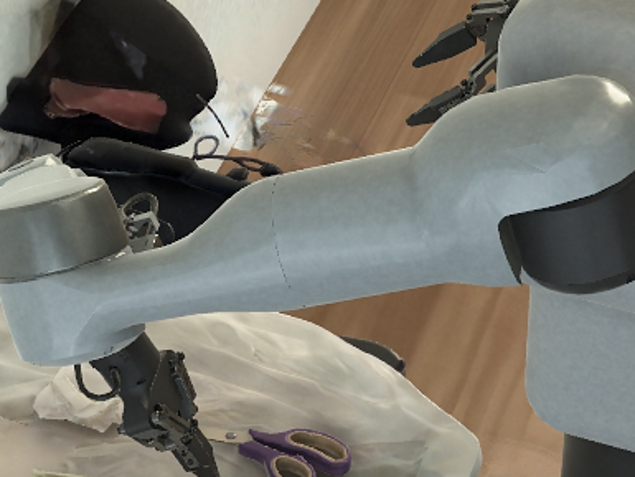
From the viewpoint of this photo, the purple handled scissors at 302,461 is 2.44 m away.
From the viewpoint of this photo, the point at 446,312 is 3.79 m away.
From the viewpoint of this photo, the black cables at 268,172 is 2.93 m away.
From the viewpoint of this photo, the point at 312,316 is 3.79 m away.
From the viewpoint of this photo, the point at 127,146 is 2.97 m away.
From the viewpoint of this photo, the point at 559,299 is 2.00 m away.
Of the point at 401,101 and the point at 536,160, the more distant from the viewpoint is the point at 401,101.
